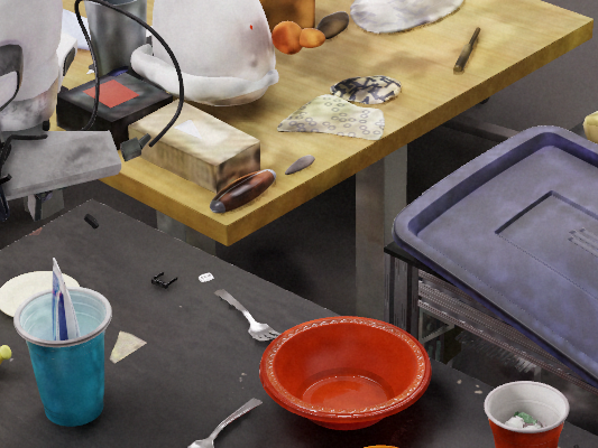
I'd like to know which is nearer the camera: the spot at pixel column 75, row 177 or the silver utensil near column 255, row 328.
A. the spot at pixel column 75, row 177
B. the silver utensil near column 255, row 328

A

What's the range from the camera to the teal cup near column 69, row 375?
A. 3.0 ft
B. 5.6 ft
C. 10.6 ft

B

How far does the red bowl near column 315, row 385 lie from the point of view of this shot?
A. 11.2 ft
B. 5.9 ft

B

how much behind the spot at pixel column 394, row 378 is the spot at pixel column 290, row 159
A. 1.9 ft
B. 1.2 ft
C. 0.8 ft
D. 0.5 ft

B

